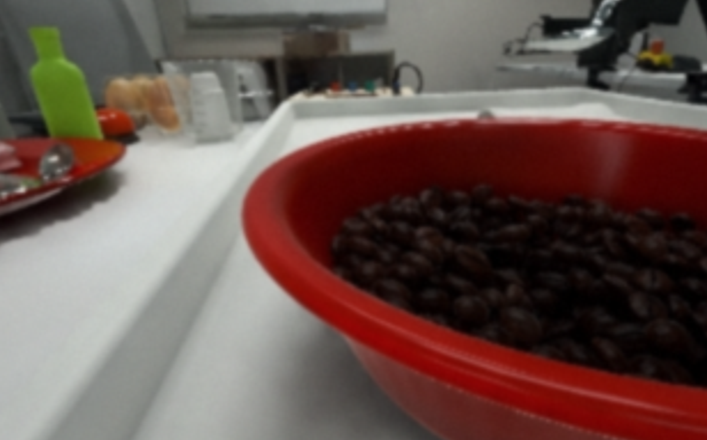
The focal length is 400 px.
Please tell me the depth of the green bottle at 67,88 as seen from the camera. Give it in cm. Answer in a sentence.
The camera's distance to the green bottle at 67,88 comes out to 40.8 cm.

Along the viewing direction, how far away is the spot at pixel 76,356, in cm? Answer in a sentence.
The depth of the spot at pixel 76,356 is 9.4 cm.

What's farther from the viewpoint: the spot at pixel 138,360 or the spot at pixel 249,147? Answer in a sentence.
Seen from the camera, of the spot at pixel 138,360 and the spot at pixel 249,147 the further one is the spot at pixel 249,147.

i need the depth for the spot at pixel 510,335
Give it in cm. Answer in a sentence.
The z-distance from the camera to the spot at pixel 510,335 is 9.6 cm.

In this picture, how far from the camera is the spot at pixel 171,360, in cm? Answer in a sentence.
The scene depth at the spot at pixel 171,360 is 12.0 cm.

